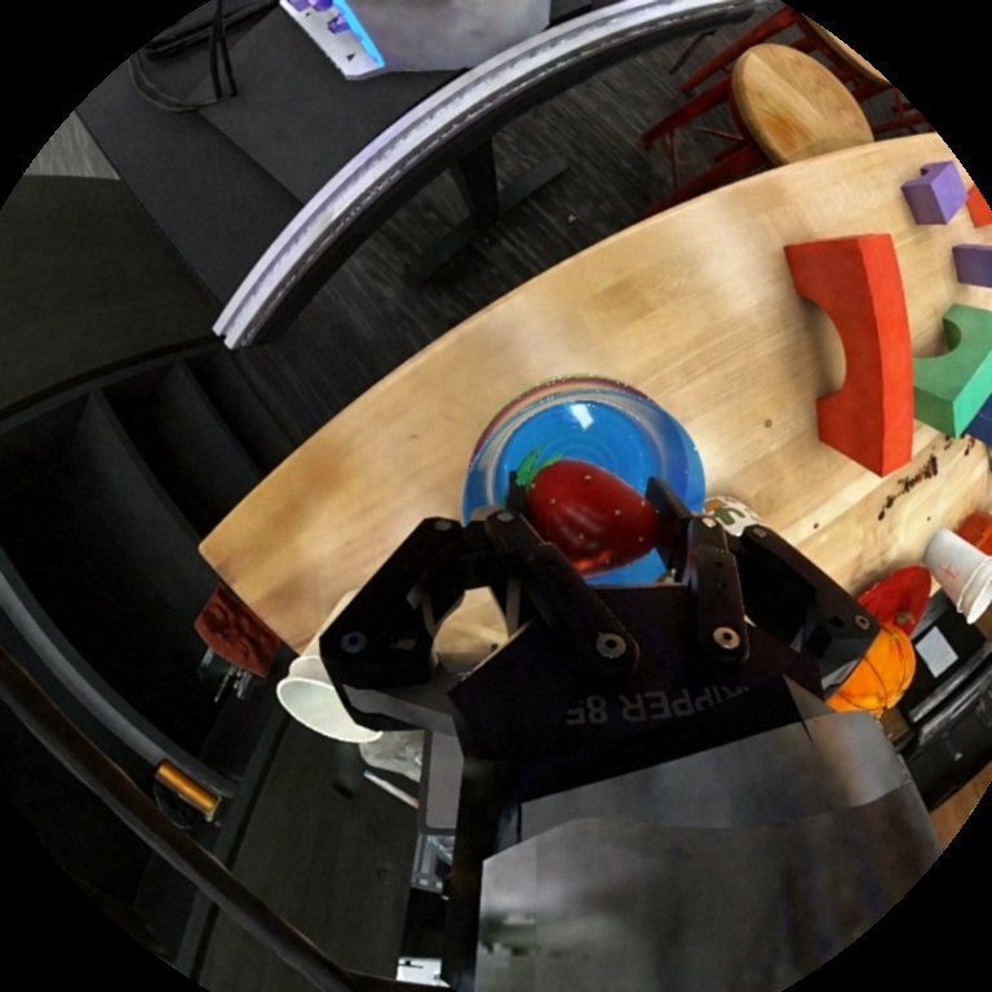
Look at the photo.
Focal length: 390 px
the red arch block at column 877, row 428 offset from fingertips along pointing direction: 2.2 centimetres
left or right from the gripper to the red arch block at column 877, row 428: right
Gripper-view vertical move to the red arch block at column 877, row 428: up
